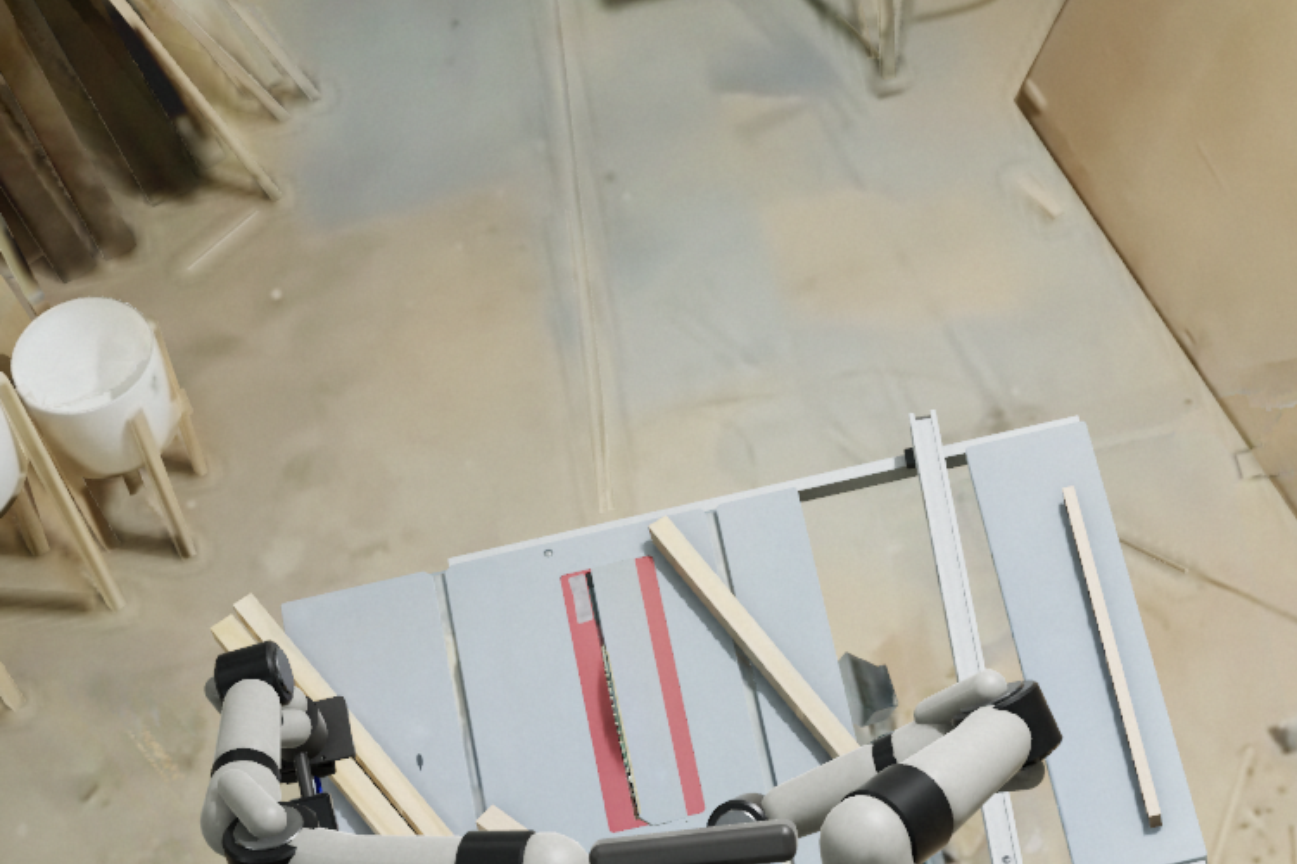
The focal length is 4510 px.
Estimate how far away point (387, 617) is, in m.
4.77
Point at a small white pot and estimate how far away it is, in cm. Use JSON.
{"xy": [113, 398], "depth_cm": 585.7}
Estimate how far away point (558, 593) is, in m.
4.76
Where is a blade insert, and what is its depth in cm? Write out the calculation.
Location: (648, 719)
Endpoints: (583, 703), (680, 684)
Span in pixels = sqrt((680 - 583)^2 + (703 - 684)^2) = 99 px
True span ≈ 10.2 cm
Depth = focal length * true span / span in pixels = 4510 * 10.2 / 99 = 464.7 cm
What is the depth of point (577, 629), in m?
4.73
